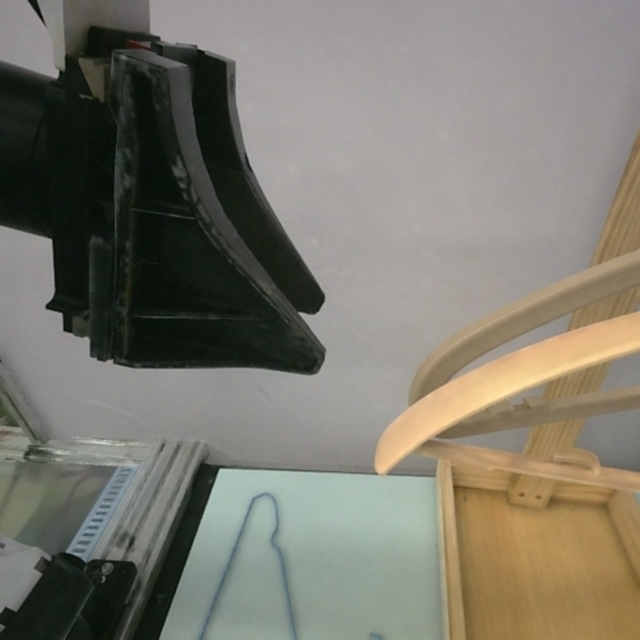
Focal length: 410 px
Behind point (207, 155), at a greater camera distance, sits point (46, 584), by 187 mm.
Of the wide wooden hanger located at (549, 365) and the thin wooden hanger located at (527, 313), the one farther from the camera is the thin wooden hanger.
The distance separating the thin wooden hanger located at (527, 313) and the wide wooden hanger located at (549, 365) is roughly 54 mm.
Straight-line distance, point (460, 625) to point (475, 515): 168 mm.
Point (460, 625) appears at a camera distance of 409 mm.
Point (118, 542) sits 561 mm from the camera.
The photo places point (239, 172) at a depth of 179 mm.
